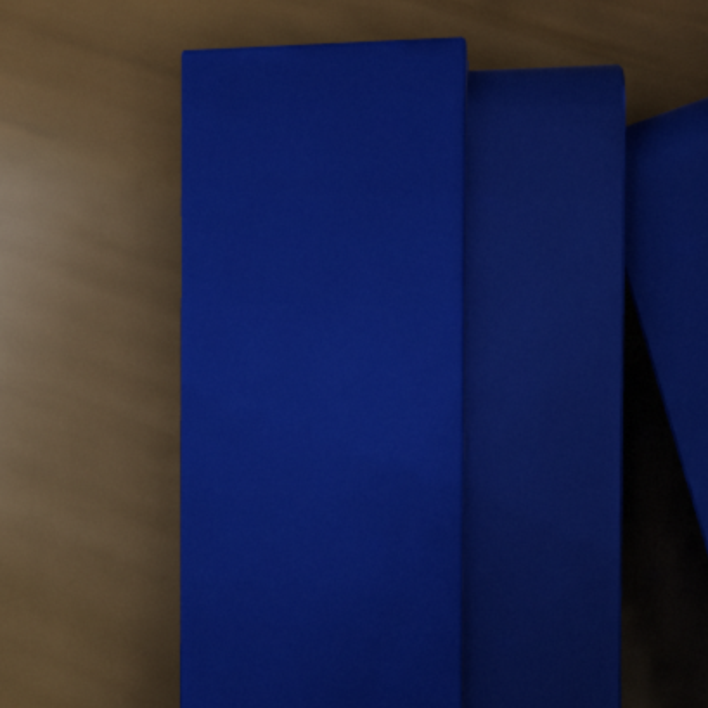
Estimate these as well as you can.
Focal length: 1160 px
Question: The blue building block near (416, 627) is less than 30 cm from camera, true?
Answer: yes

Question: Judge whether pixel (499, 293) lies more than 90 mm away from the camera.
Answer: yes

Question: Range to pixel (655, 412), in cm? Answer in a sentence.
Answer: The distance from the camera to pixel (655, 412) is 17.9 cm.

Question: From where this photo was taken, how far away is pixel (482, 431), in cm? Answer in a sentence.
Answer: In this image, the depth of pixel (482, 431) is roughly 15.2 cm.

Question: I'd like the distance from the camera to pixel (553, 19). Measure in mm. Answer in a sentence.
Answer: The distance from the camera to pixel (553, 19) is 185 mm.

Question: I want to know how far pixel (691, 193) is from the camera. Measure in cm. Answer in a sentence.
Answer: The z-distance from the camera to pixel (691, 193) is 15.3 cm.

